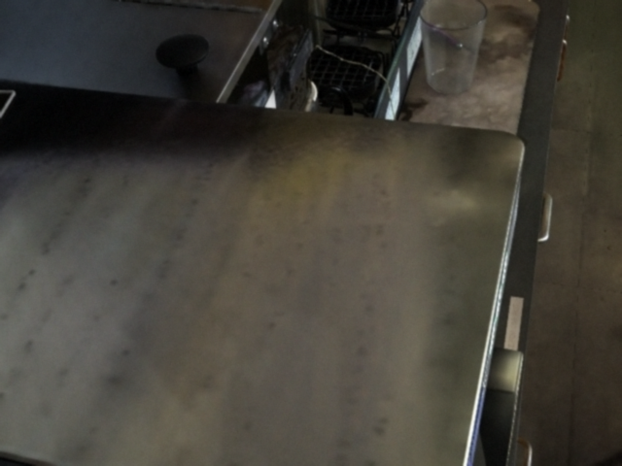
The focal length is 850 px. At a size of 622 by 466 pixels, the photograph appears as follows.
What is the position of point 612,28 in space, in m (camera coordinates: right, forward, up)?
(1.002, 2.817, 0.679)

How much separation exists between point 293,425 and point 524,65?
41.66 inches

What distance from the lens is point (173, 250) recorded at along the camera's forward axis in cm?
37.8

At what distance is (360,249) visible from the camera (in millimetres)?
367

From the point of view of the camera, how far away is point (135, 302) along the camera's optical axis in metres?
0.358

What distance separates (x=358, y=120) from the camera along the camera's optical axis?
0.432m

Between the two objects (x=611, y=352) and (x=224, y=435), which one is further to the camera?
(x=611, y=352)

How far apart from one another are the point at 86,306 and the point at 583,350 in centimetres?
173.9

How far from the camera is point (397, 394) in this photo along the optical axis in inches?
12.30

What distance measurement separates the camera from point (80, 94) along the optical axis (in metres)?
0.473

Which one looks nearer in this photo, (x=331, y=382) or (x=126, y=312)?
(x=331, y=382)

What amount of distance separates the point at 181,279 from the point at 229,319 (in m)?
0.033

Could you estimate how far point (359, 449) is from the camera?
29.8 centimetres

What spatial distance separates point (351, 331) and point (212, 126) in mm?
156

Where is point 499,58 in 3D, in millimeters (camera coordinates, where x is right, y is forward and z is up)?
(284, 1281, 263)

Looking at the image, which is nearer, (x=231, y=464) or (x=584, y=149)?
(x=231, y=464)

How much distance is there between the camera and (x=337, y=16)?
3.945ft

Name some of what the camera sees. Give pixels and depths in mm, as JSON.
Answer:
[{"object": "clear plastic container", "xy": [455, 33], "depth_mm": 1140}]
